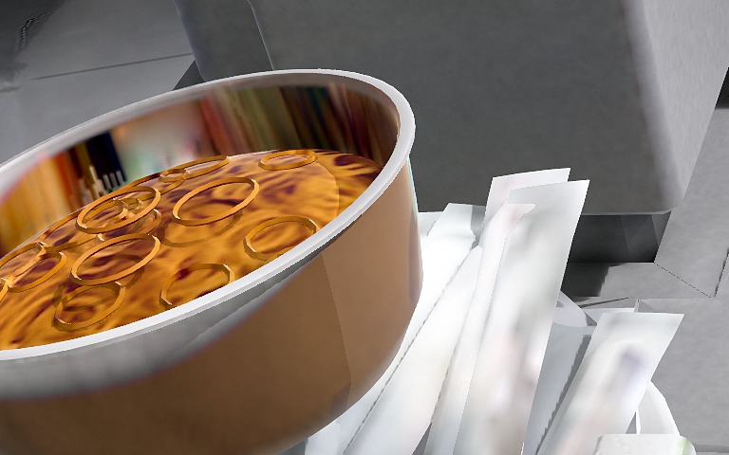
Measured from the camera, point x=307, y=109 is 0.471 metres away.
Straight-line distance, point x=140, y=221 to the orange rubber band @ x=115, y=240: 0.017 metres.
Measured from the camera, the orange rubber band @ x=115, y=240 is 0.427 metres away.
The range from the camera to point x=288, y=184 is 0.441 metres.
